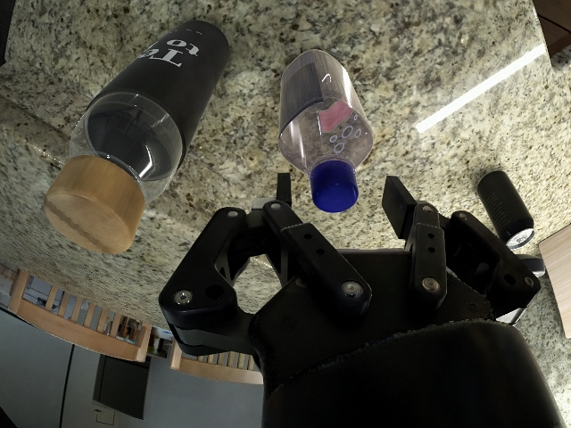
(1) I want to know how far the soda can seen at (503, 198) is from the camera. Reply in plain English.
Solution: The distance from the camera to the soda can seen at (503, 198) is 33.3 centimeters.
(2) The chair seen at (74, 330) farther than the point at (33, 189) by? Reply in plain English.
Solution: The chair seen at (74, 330) sits deeper in the scene than the point at (33, 189), by 38.1 centimeters.
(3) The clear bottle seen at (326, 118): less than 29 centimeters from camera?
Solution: Yes
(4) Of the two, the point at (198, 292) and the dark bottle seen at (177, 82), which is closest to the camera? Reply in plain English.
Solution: In the depth comparison of the point at (198, 292) and the dark bottle seen at (177, 82), the closer one is the point at (198, 292).
